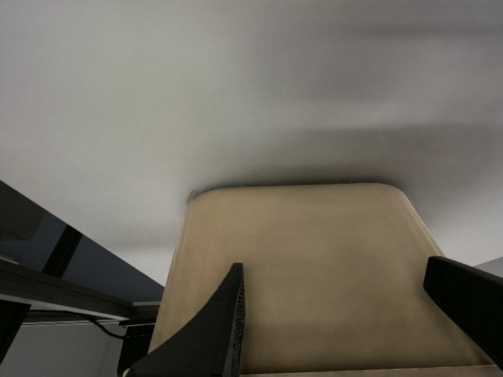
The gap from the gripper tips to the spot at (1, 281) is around 37.4 cm.
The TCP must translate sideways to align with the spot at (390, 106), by 3.8 cm to the right.
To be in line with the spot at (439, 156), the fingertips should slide 10.1 cm to the right.
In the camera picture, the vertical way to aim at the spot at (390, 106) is up.
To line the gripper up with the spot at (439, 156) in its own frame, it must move 5.9 cm up.
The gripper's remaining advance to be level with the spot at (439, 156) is 6.3 cm.
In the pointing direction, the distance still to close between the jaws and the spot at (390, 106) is 3.3 cm.
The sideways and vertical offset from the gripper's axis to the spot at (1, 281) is 34.3 cm to the left and 9.3 cm down.
